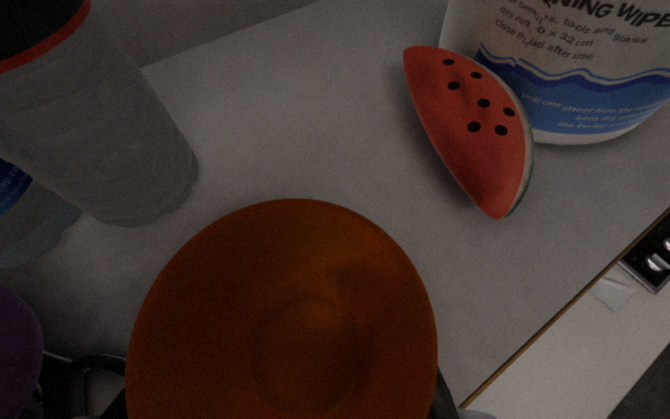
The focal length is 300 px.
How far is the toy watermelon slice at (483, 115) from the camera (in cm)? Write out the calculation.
Real size ≈ 5.2 cm
Opposite edges: (433, 146), (516, 96)
Size in pixels = √((516 - 433)² + (146 - 96)²) = 97 px
Depth = focal length × real size / size in pixels = 300 × 5.2 / 97 = 16.1 cm
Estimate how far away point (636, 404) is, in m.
1.325
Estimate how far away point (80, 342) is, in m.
0.152
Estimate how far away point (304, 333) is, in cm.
15.1
